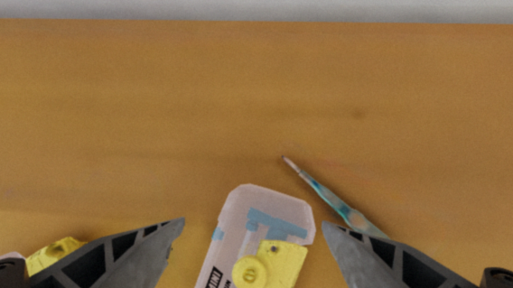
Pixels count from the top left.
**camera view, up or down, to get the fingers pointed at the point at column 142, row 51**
up

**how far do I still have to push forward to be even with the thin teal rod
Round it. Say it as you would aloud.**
four centimetres

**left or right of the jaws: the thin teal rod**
right

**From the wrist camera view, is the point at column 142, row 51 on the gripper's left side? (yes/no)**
yes

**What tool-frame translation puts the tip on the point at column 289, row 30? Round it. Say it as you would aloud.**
three centimetres to the right, eleven centimetres up, seven centimetres forward

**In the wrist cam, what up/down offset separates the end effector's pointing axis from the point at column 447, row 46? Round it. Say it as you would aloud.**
ten centimetres up

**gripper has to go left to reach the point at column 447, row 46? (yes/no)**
no

